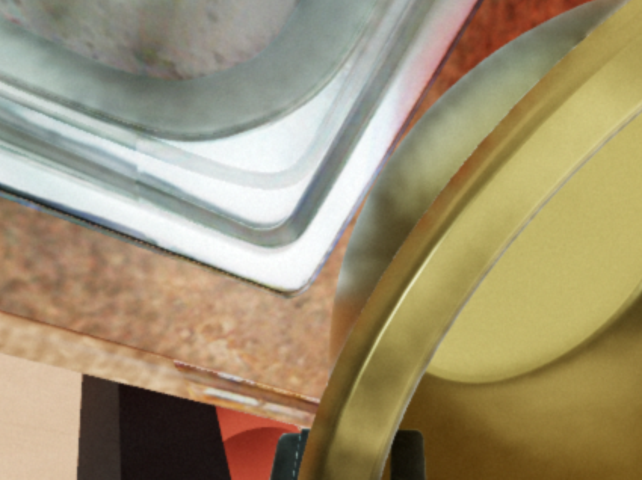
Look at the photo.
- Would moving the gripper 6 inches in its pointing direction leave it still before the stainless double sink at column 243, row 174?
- Yes.
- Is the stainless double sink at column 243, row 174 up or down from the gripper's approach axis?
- Down.
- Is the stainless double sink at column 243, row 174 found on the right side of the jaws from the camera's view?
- No.
